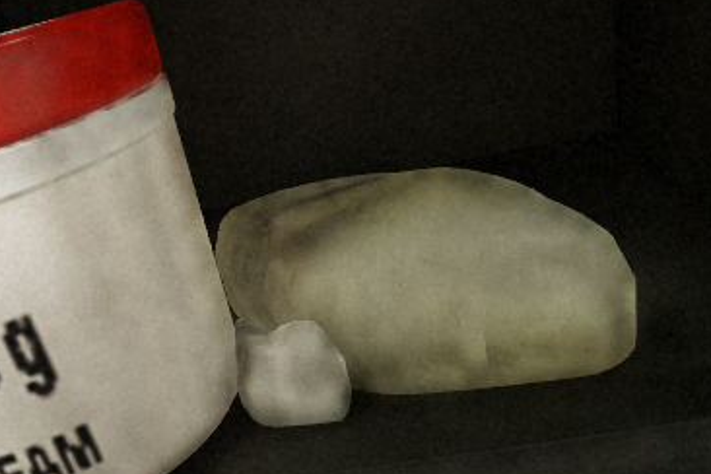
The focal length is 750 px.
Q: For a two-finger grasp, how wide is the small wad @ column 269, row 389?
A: Approximately 1.0 in
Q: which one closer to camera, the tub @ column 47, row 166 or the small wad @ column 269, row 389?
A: The tub
